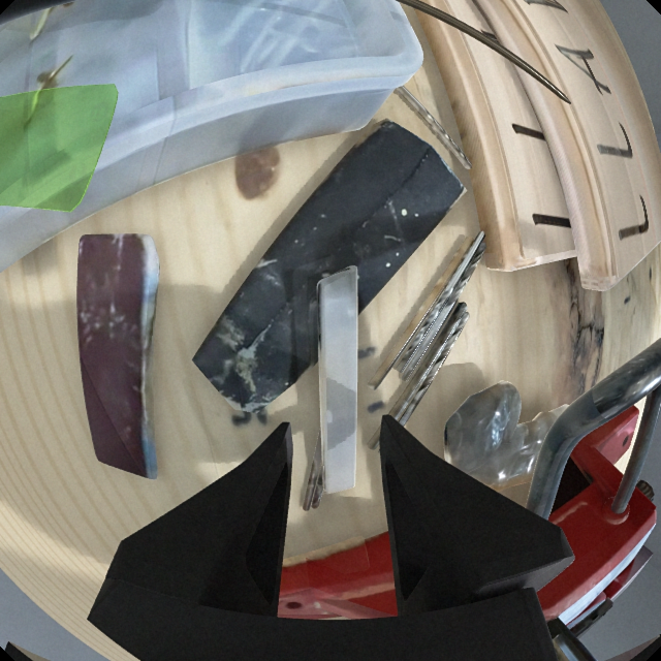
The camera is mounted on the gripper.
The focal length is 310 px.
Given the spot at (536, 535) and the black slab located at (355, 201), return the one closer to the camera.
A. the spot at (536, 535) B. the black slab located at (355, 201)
A.
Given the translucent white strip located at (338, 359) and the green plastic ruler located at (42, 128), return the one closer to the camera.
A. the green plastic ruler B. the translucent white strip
A.
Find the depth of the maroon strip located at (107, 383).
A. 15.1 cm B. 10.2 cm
B.
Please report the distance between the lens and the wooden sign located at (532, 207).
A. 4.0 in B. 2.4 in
A.
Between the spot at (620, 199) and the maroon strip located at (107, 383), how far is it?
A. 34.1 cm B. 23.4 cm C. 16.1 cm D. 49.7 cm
B.
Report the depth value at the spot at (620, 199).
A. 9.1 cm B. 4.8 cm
A.
